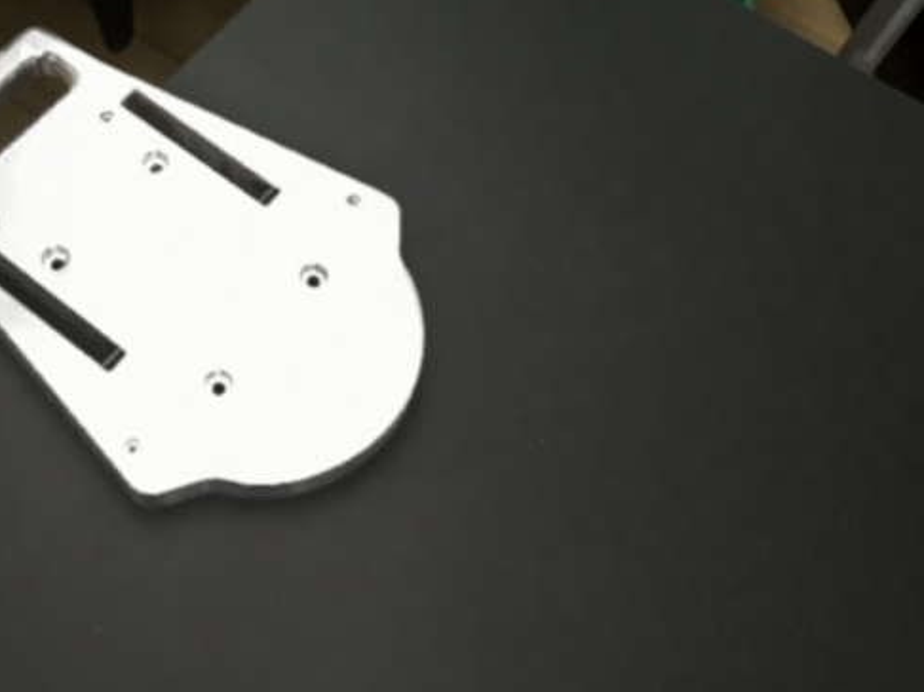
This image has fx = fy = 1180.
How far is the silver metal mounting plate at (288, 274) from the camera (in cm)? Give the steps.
True span ≈ 16.9 cm
Opposite edges: (36, 381), (298, 153)
Apparent span = √((298 - 36)² + (381 - 153)²) = 347 px
Distance from the camera = focal length · true span / apparent span = 1180 · 16.9 / 347 = 57.5 cm
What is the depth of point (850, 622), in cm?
51.1
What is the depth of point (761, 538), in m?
0.53
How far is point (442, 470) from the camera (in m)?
0.54
